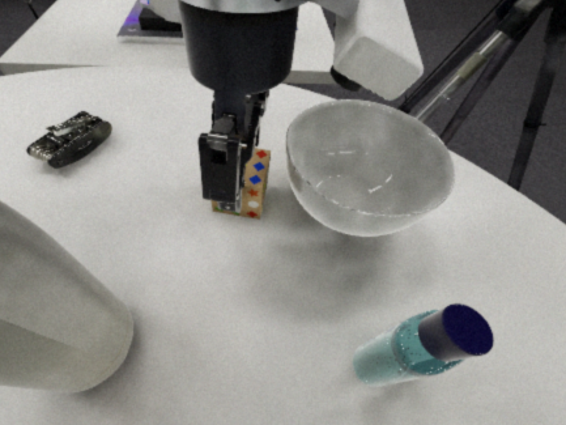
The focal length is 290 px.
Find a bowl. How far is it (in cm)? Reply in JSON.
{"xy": [343, 148], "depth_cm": 34.7}
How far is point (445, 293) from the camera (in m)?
0.273
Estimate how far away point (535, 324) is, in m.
0.259
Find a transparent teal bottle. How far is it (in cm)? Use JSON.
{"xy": [378, 364], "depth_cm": 19.0}
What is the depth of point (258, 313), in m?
0.256
